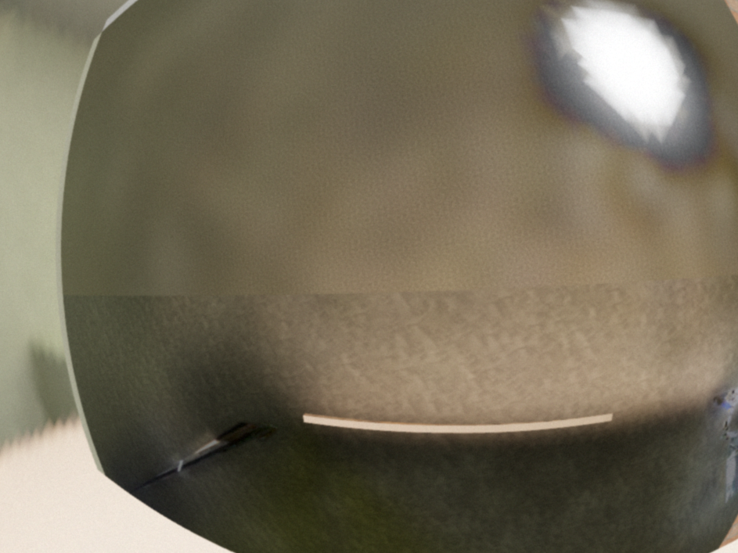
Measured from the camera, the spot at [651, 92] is 441 mm away.
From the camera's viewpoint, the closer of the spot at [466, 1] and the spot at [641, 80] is the spot at [641, 80].
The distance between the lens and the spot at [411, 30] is 590 mm.
